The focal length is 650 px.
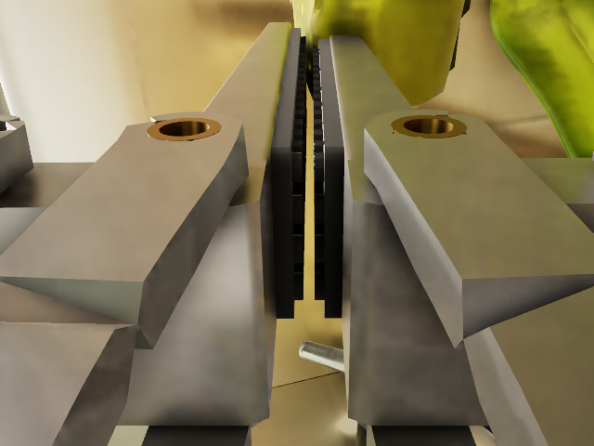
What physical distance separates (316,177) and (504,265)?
0.036 meters

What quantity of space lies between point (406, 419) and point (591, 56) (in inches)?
7.28

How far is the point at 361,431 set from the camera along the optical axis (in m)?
0.242

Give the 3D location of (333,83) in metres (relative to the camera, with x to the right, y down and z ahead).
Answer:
(0.005, -0.019, 0.088)

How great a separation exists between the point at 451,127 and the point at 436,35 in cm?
6.9

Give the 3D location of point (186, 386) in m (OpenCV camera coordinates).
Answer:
(-0.010, 0.015, 0.058)

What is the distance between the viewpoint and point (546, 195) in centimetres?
4.0

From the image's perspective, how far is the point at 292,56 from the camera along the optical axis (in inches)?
4.10

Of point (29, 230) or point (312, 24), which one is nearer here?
point (29, 230)

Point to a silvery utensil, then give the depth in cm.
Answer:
[316, 354], 20.7 cm

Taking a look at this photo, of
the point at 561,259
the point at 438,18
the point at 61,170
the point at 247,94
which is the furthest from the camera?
the point at 438,18

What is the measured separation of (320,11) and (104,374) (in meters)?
0.099

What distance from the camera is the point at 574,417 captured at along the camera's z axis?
0.89 inches

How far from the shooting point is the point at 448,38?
0.387ft

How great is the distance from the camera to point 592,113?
0.648 ft

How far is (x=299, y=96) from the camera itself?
8.8cm

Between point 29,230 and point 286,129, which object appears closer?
point 29,230

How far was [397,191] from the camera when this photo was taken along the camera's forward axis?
0.141ft
